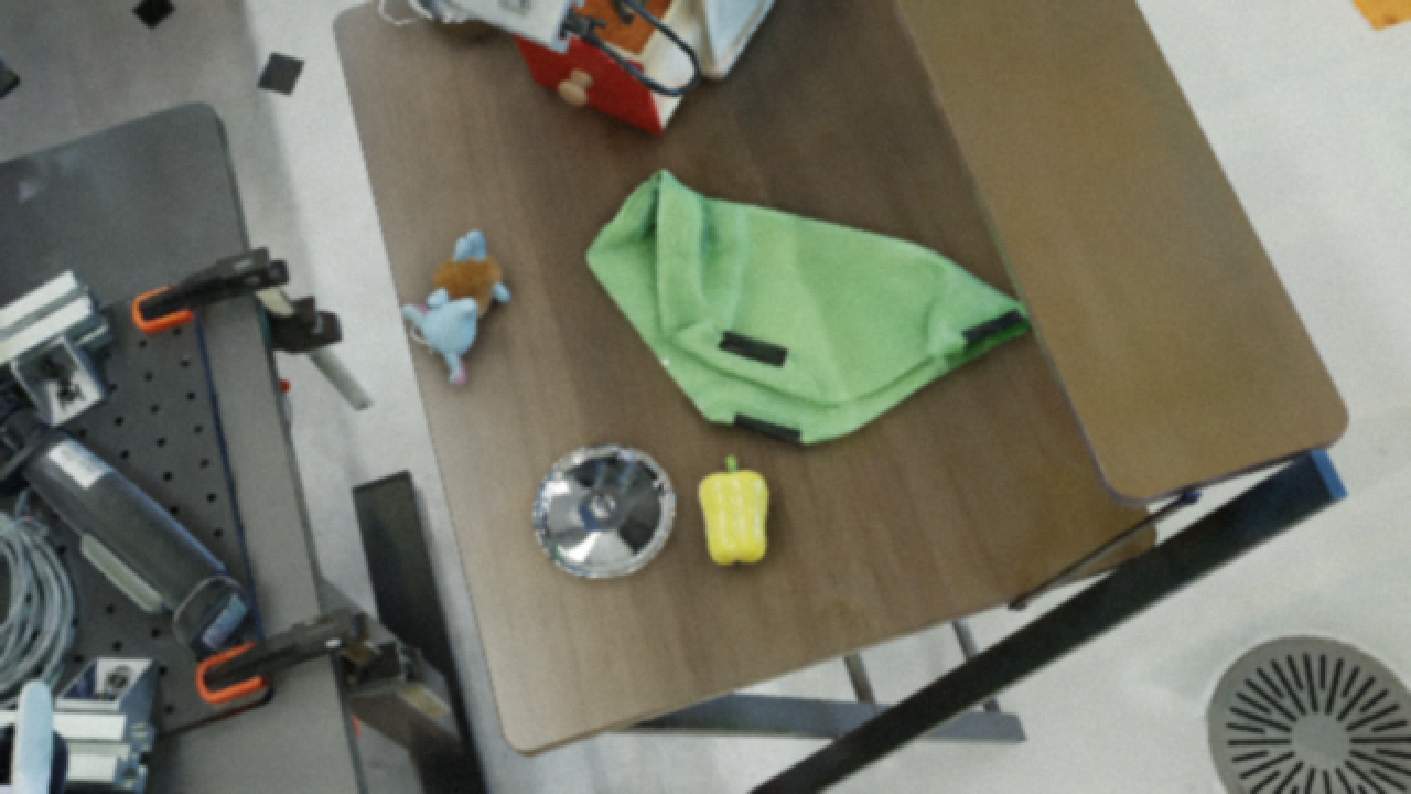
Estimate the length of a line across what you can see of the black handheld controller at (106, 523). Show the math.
Physical span ~ 5.0 cm
Edges: (83, 553), (136, 487)
Span in pixels = sqrt((136 - 83)**2 + (553 - 487)**2) = 85 px
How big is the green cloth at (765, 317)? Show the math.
Physical span ~ 27.0 cm
Edges: (591, 267), (947, 371)
Span in pixels = sqrt((947 - 591)**2 + (371 - 267)**2) = 371 px
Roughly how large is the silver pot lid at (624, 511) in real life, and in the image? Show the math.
Physical span ~ 9.7 cm
Edges: (533, 511), (674, 511)
Span in pixels = 674 - 533 = 141 px
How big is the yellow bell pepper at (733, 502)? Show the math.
Physical span ~ 7.1 cm
Edges: (733, 457), (733, 562)
Span in pixels = 562 - 457 = 105 px
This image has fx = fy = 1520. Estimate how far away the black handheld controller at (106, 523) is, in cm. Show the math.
Depth = focal length * physical span / span in pixels = 1520 * 5.0 / 85 = 89.4 cm
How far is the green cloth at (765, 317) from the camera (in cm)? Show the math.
Depth = focal length * physical span / span in pixels = 1520 * 27.0 / 371 = 110.6 cm
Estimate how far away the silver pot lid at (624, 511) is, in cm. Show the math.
Depth = focal length * physical span / span in pixels = 1520 * 9.7 / 141 = 104.6 cm
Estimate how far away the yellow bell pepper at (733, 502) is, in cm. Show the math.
Depth = focal length * physical span / span in pixels = 1520 * 7.1 / 105 = 102.8 cm
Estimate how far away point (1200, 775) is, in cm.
160.6
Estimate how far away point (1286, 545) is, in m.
1.692
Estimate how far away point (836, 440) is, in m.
1.045
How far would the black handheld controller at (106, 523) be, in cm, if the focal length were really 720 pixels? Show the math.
Depth = focal length * physical span / span in pixels = 720 * 5.0 / 85 = 42.4 cm
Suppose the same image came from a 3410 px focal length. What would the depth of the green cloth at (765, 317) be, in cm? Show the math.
Depth = focal length * physical span / span in pixels = 3410 * 27.0 / 371 = 248.2 cm
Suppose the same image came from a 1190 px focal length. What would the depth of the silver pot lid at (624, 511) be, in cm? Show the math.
Depth = focal length * physical span / span in pixels = 1190 * 9.7 / 141 = 81.9 cm
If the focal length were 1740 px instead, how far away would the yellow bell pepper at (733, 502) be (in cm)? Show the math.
Depth = focal length * physical span / span in pixels = 1740 * 7.1 / 105 = 117.7 cm
